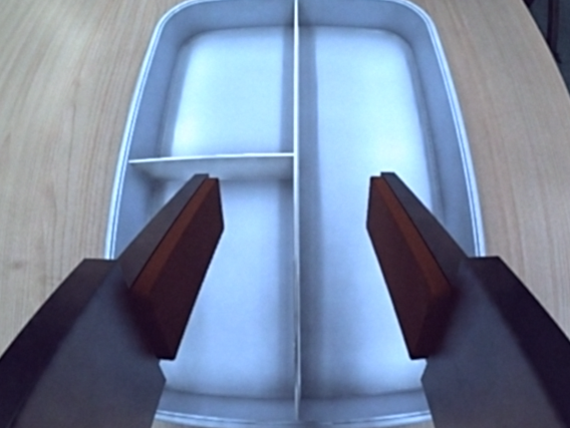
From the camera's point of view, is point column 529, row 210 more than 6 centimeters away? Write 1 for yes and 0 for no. 1
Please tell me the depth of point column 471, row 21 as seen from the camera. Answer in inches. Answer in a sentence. The distance from the camera to point column 471, row 21 is 7.5 inches.
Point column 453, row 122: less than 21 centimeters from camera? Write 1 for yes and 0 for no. 1
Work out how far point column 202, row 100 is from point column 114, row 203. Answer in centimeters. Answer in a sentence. The distance of point column 202, row 100 from point column 114, row 203 is about 7.7 centimeters.
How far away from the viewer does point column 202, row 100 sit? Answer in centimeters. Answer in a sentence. Measured from the camera, point column 202, row 100 is 17.2 centimeters away.
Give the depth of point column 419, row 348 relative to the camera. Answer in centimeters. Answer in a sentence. The camera is separated from point column 419, row 348 by 4.5 centimeters.
